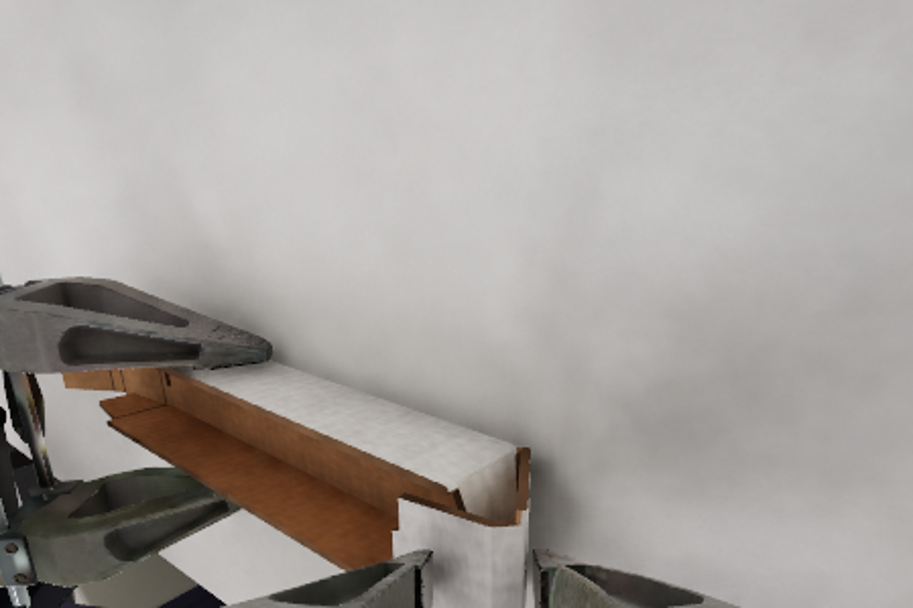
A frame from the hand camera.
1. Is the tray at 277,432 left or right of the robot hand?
left
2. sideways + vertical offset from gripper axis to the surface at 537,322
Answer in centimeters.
1.3cm to the right, then 5.6cm up
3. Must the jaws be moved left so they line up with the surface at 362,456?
yes
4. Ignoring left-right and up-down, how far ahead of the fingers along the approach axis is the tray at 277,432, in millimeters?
84mm
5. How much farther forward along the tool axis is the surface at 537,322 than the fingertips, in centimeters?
1.1cm
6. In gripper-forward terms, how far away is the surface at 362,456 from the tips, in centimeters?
1.2cm
